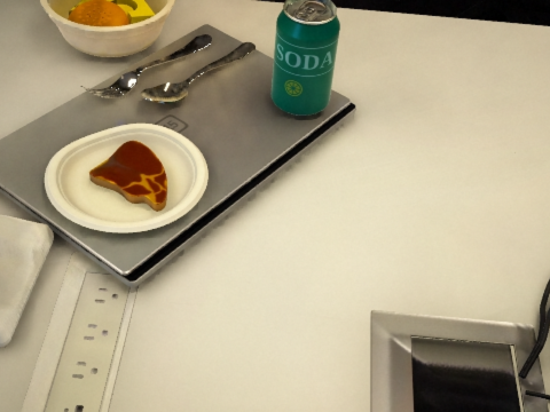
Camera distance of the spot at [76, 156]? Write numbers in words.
eight hundred twelve millimetres
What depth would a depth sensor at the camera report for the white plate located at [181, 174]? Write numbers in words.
eight hundred twelve millimetres
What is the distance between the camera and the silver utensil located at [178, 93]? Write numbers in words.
nine hundred two millimetres
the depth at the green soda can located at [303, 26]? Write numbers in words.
eight hundred eight millimetres
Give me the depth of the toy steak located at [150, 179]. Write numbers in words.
seven hundred eighty-nine millimetres
